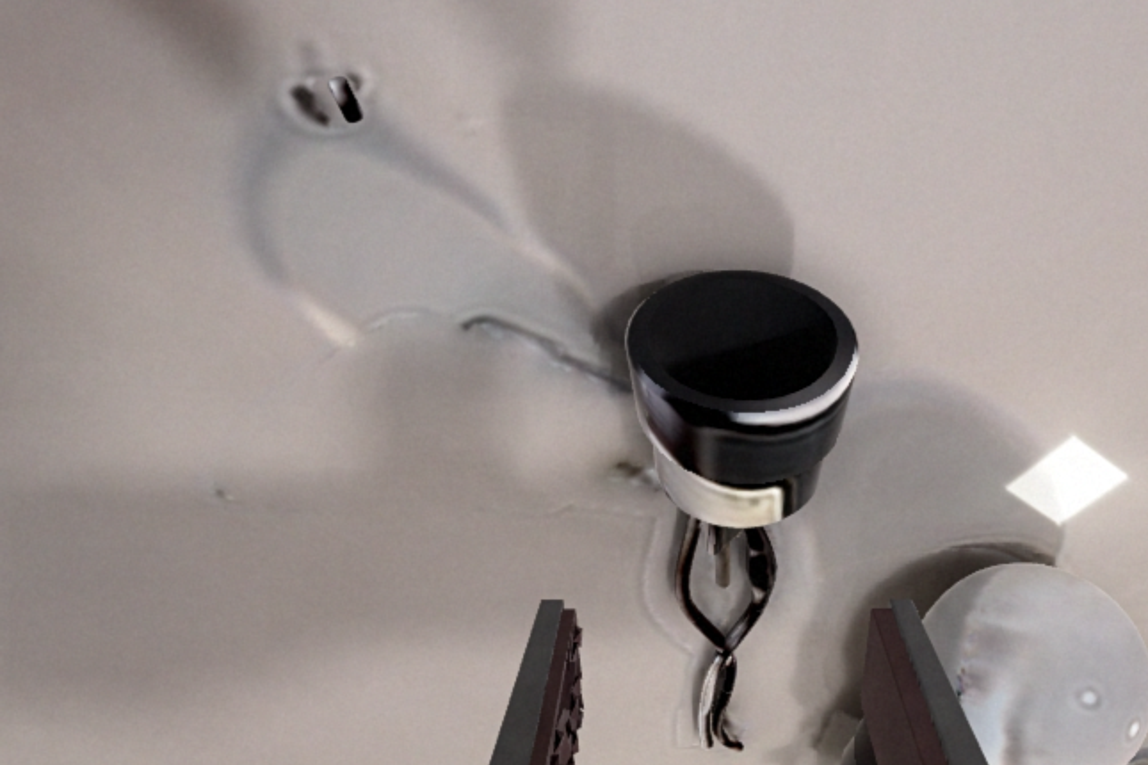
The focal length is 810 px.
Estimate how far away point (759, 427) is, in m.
0.138
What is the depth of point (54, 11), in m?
0.135
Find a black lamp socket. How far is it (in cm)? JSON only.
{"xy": [703, 358], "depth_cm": 17.3}
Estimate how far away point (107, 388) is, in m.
0.181
